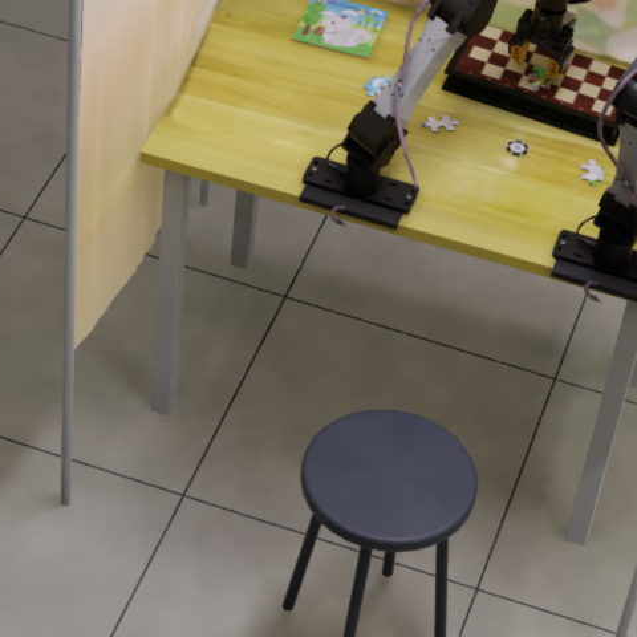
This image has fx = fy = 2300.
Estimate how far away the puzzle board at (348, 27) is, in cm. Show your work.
Real size ≈ 14.9 cm
Endpoints: (302, 16), (377, 35)
Apparent size = √((377 - 302)² + (35 - 16)²) = 77 px
Depth = focal length × real size / apparent size = 2300 × 14.9 / 77 = 445.1 cm
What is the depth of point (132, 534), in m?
4.403
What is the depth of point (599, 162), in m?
4.180
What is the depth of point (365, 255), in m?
5.020
